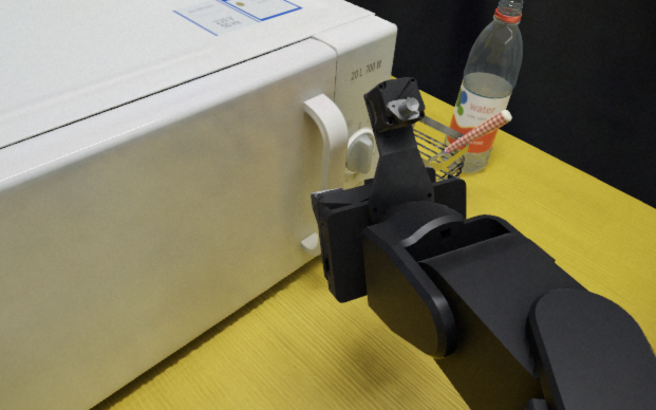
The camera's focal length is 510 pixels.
(1) Depth reading at the clear plastic bottle located at (485, 57)?
Solution: 59.6 cm.
(2) From where the camera is, is pixel (317, 25) the more distant one compared to pixel (414, 215)? Answer yes or no.
Solution: Yes.
(3) How far off is pixel (6, 343) from whoever took this picture?
Solution: 32.3 cm.
(4) Estimate how far from the lens pixel (167, 90) is.
Solution: 34.3 cm.
